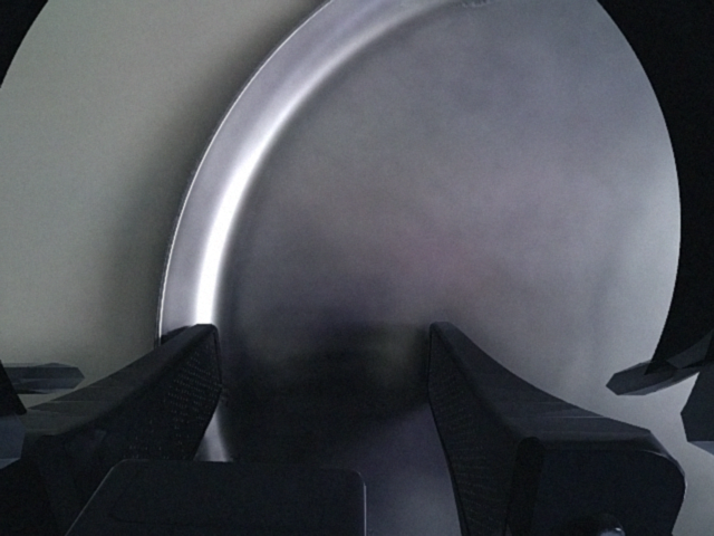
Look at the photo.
**Question:** How far from the camera would you say pixel (90, 194) is?
**Answer:** 14.5 cm

**Question:** I'm wondering how far pixel (293, 82) is from pixel (61, 288).
**Answer:** 10.0 cm

**Question:** camera to pixel (61, 288) distance pls
**Answer:** 14.2 cm

**Question:** In the actual world, pixel (292, 227) is how far from pixel (202, 273)?
**Answer:** 3.1 cm

**Question:** what is distance of pixel (111, 151) to the camera
**Answer:** 14.7 cm

**Question:** Say the depth of pixel (202, 273).
**Answer:** 13.4 cm

**Question:** At what distance from the camera does pixel (16, 99) appear?
**Answer:** 14.9 cm

